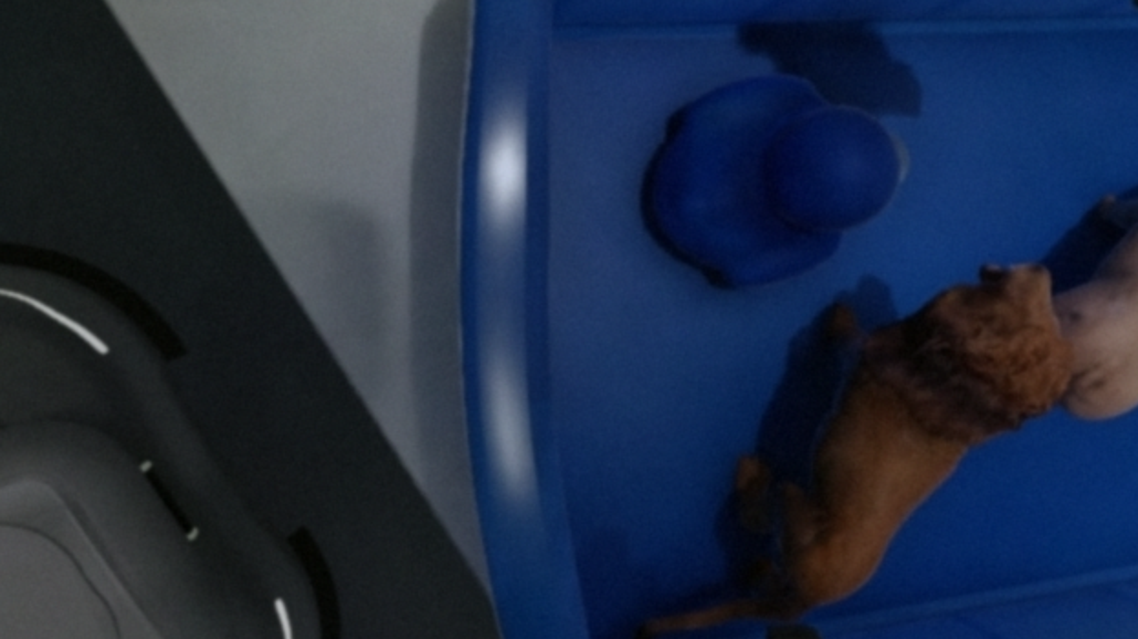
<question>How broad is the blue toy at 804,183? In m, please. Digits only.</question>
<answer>0.046</answer>
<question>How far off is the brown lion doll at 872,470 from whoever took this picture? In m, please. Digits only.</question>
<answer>0.229</answer>
